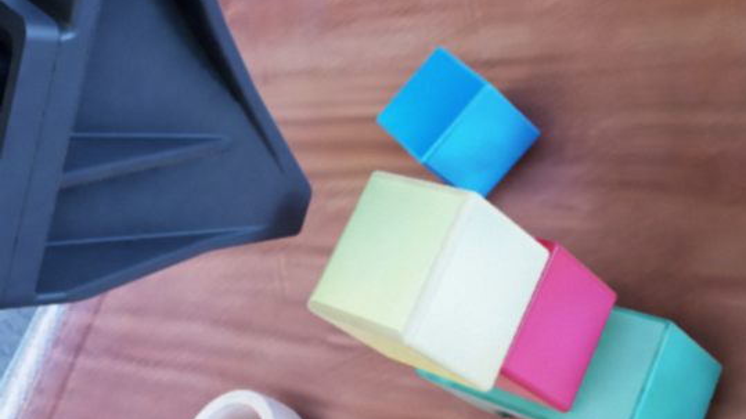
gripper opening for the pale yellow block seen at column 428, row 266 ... 1.5 inches.
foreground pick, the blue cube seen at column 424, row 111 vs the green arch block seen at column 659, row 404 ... The green arch block.
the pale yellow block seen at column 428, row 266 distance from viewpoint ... 7.3 inches.
